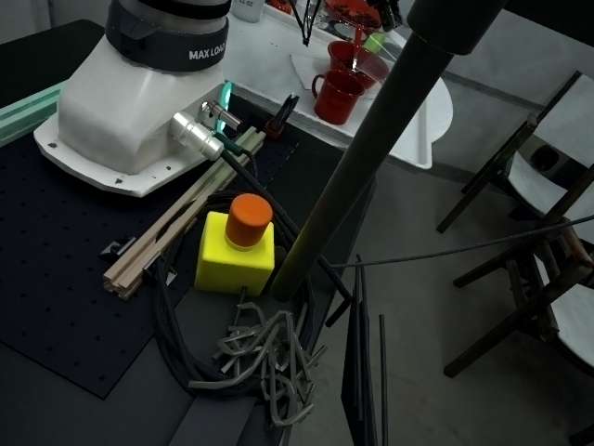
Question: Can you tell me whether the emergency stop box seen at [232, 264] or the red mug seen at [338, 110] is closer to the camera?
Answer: The emergency stop box.

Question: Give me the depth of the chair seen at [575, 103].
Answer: Approximately 1741 mm.

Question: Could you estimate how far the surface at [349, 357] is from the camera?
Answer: Approximately 507 mm.

